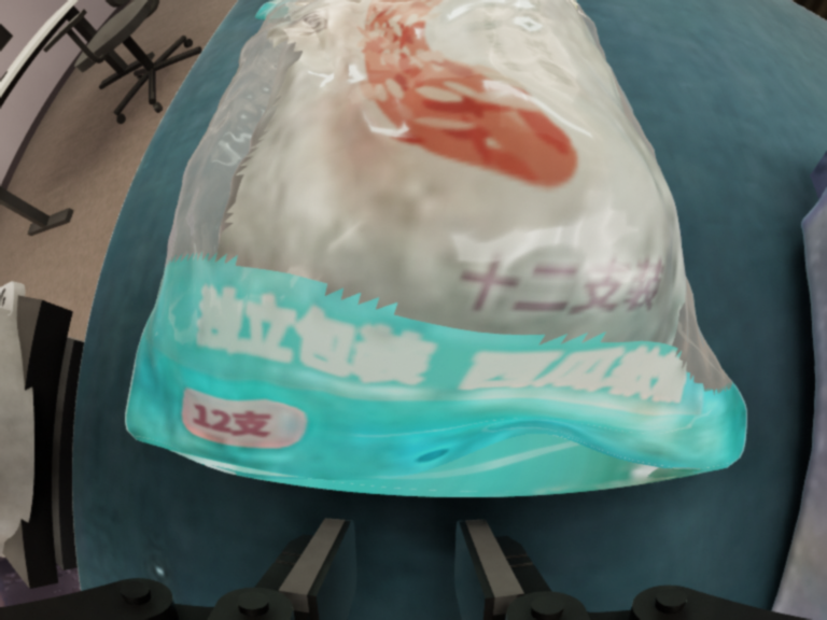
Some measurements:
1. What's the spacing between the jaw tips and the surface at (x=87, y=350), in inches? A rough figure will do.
Approx. 7 in
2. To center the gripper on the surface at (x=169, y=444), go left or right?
Left
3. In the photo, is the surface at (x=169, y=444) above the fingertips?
Yes
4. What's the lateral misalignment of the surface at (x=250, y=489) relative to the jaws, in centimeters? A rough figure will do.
Left: 5 cm
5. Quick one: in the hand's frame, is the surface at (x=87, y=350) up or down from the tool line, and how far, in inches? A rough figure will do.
Up: 2 in
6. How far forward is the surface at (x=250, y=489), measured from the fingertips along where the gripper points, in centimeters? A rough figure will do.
Approx. 3 cm
